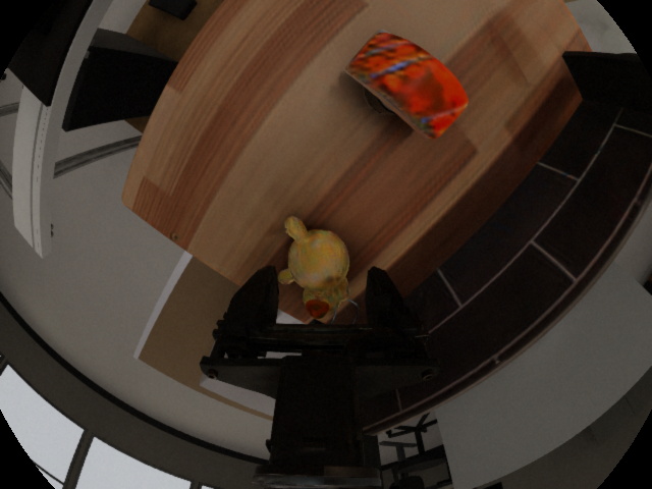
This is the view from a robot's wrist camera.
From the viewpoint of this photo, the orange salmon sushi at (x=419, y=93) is 8.7 cm away.
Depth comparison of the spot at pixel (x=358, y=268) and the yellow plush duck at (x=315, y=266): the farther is the spot at pixel (x=358, y=268).
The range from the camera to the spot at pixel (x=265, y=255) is 18.6 cm.
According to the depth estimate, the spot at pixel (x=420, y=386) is 14.0 cm from the camera.
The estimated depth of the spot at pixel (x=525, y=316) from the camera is 10.7 cm.
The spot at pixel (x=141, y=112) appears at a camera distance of 43.2 cm.
